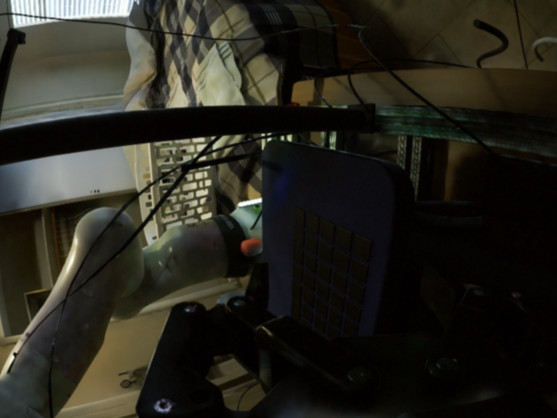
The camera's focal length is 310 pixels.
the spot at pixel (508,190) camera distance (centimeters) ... 24.6
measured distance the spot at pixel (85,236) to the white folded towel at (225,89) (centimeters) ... 65.6
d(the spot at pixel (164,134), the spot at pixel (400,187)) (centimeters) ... 20.2
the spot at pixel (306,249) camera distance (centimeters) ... 27.0
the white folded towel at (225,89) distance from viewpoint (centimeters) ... 87.1
